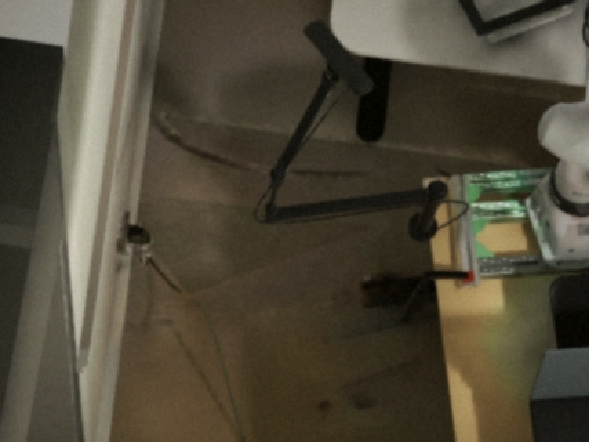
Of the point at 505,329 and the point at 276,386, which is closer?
the point at 505,329

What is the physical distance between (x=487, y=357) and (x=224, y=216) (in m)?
1.077

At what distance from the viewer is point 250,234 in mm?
5746

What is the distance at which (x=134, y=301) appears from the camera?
18.610 feet

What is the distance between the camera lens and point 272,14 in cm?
593.1

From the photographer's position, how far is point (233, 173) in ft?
19.003

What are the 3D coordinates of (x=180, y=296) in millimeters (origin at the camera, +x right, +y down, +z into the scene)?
(-278, 183, 5685)

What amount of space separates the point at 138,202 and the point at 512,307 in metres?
1.193

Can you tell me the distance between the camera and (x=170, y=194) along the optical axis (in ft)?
18.909

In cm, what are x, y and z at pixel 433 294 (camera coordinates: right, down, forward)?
(29.7, 15.7, 497.5)

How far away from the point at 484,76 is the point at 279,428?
1.056 meters

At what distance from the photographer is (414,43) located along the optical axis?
5126 mm

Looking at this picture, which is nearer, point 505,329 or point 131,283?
point 505,329

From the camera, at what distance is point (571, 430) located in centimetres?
466.6

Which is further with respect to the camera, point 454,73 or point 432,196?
point 454,73

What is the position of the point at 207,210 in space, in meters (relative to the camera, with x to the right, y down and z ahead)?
(-0.214, -0.025, 5.757)

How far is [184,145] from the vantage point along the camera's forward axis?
5.805 m

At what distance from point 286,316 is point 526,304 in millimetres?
903

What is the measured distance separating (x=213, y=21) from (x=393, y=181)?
61.6 cm

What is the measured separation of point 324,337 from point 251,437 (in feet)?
1.001

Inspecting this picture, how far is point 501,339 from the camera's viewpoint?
4913mm
